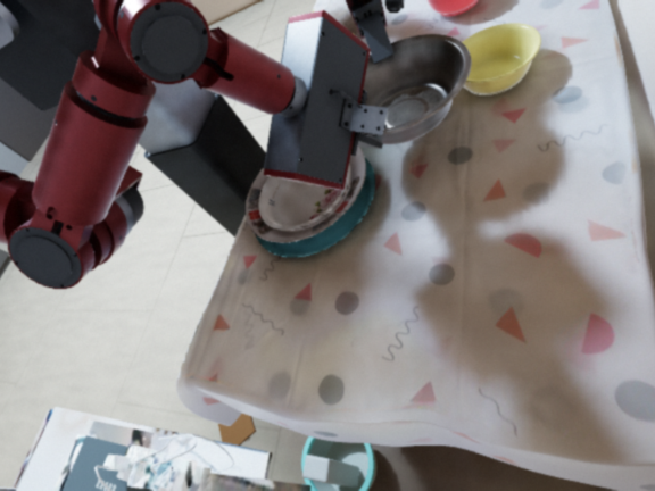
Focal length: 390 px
<question>which is nearer, the spot at (585, 97) or the yellow bowl located at (511, 50)
[A] the yellow bowl located at (511, 50)
[B] the spot at (585, 97)</question>
<answer>B</answer>
<question>The spot at (585, 97) to the yellow bowl located at (511, 50), how far?
[A] 57 cm
[B] 29 cm
[C] 115 cm
[D] 14 cm</question>
<answer>D</answer>
<question>Which lies at the greater depth: the spot at (221, 204) or the plate located at (263, 229)?
[A] the spot at (221, 204)
[B] the plate located at (263, 229)</question>
<answer>A</answer>
<question>If you measured from the camera, how much farther would the spot at (245, 368) be than the spot at (106, 75)?
[A] 199 cm
[B] 46 cm
[C] 96 cm
[D] 22 cm</question>
<answer>D</answer>
